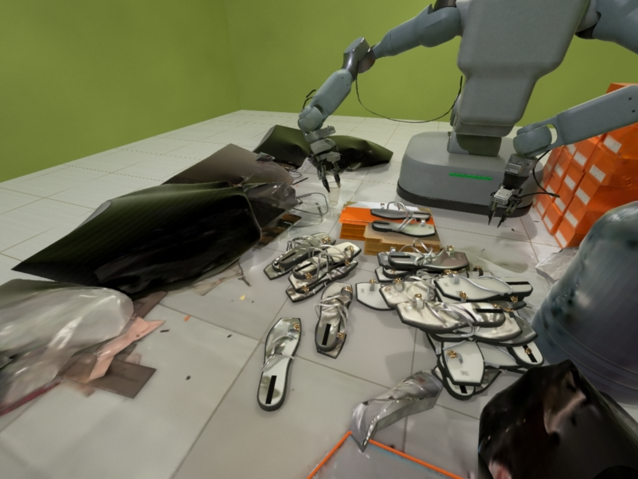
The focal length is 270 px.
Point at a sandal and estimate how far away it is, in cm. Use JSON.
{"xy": [476, 290], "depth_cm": 73.2}
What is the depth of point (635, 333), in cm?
51.3
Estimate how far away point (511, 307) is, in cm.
73.2
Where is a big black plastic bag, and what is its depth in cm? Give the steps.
Pixel: (129, 239)
Edges: (13, 270), (255, 218)
Span in pixels = sqrt((255 - 13)^2 + (270 - 218)^2) = 248 px
Actual span ≈ 92.0 cm
Depth = focal length * actual span / span in pixels = 270 * 92.0 / 248 = 100.2 cm
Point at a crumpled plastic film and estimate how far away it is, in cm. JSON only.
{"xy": [414, 388], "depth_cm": 61.6}
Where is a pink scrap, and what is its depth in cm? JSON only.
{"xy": [113, 347], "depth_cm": 72.3}
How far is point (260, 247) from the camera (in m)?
1.082
